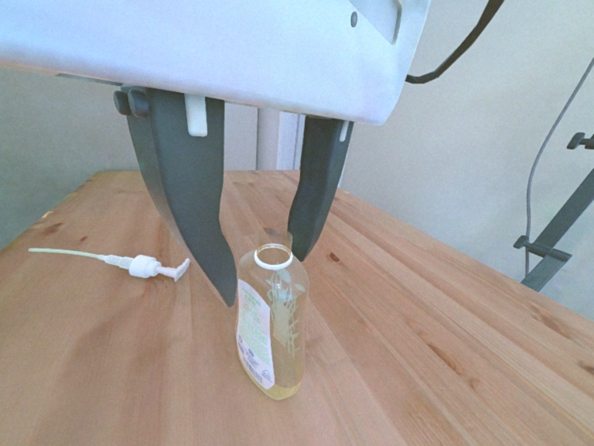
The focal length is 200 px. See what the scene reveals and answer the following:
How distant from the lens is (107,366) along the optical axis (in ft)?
0.572

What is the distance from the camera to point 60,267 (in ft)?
0.873

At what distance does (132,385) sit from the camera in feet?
0.540

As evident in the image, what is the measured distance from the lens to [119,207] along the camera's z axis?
42.9cm

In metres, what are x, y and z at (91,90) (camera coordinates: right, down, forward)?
(-0.569, -0.365, 0.548)

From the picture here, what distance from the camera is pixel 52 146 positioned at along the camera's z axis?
0.558 metres

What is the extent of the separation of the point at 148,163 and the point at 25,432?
0.748 feet

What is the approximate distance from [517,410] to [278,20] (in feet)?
1.078

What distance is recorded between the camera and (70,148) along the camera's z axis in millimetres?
577

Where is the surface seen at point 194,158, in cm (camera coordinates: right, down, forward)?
(-3.2, -2.0, 6.1)

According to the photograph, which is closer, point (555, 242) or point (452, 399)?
point (452, 399)

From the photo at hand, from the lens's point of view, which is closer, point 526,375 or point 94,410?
point 94,410

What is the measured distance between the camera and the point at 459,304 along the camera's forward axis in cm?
28.4

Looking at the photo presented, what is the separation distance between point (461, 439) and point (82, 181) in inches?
38.44

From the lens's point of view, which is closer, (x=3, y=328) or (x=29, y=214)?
(x=3, y=328)

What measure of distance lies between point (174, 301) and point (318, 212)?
0.218 metres

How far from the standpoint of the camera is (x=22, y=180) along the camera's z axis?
0.560m
